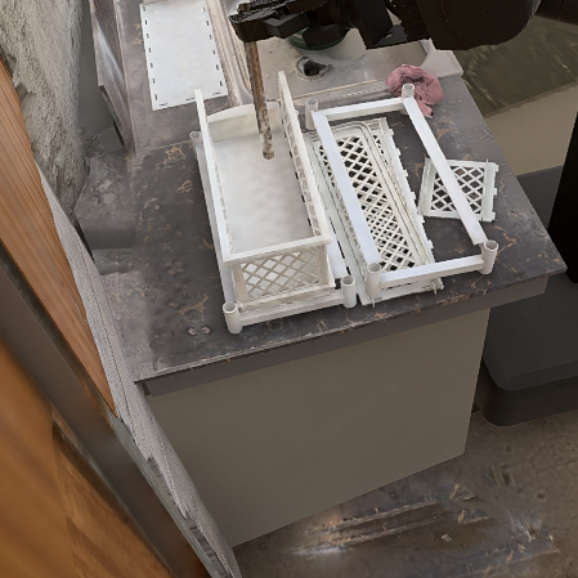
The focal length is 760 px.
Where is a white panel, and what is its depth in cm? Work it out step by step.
Location: (186, 70)
Endpoints: (144, 45), (212, 31)
Size in the image = sqrt((212 - 144)^2 + (45 - 31)^2) = 69 px
Physical size ≈ 14.3 cm
Depth = focal length * physical size / size in the image = 760 * 14.3 / 69 = 157.5 cm
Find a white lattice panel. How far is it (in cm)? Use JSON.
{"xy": [393, 200], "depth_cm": 120.4}
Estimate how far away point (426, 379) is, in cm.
139.3
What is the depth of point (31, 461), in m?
0.54
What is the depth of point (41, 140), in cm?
116.0
